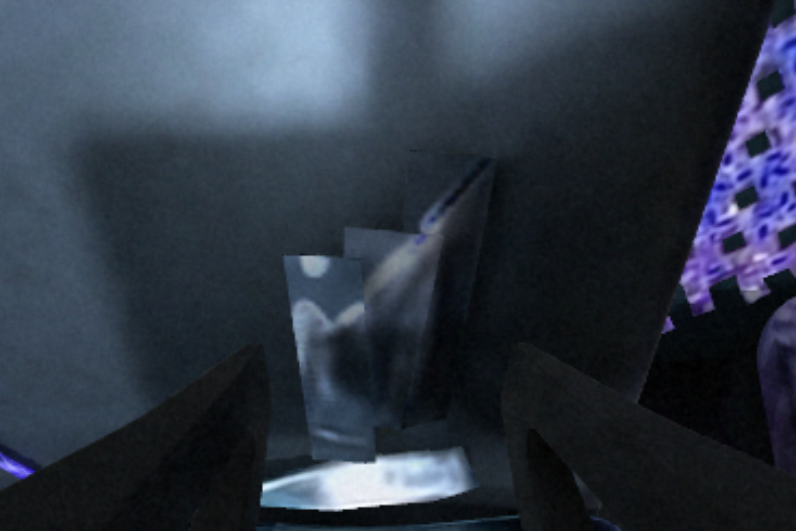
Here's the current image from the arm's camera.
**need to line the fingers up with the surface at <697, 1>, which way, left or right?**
Right, as far as I can tell.

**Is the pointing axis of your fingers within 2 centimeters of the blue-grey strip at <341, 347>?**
Yep.

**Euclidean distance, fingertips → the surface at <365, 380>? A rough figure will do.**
It's 1 centimeter.

